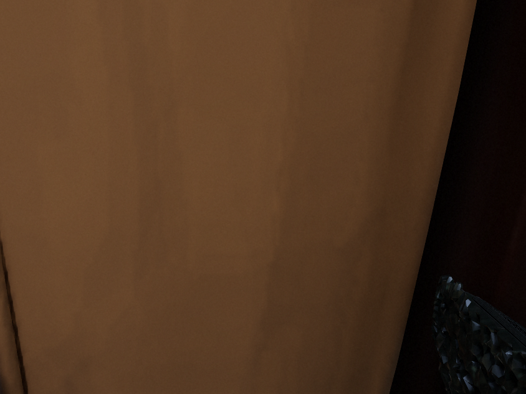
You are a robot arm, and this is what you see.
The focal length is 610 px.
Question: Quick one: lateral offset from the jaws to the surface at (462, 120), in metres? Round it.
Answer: 0.05 metres right

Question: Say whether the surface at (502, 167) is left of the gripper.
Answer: no

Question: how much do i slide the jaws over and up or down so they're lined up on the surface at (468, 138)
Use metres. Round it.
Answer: 0.05 metres right and 0.03 metres up

